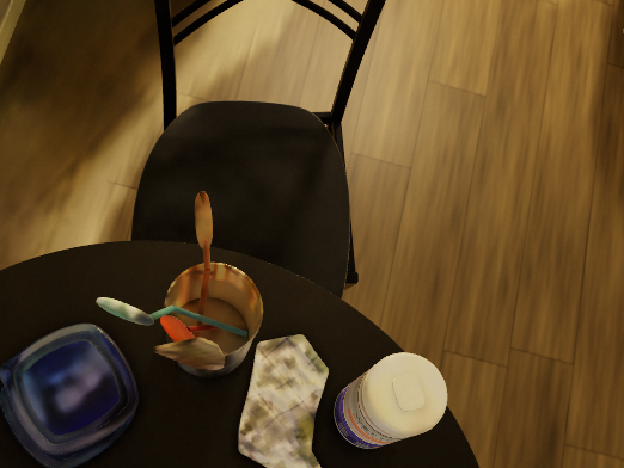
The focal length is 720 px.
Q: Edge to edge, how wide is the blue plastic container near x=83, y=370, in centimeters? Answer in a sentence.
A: Measured across, the blue plastic container near x=83, y=370 comes to 17.7 cm.
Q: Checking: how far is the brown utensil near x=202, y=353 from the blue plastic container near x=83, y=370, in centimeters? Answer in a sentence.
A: The real-world distance between the brown utensil near x=202, y=353 and the blue plastic container near x=83, y=370 is approximately 27.2 cm.
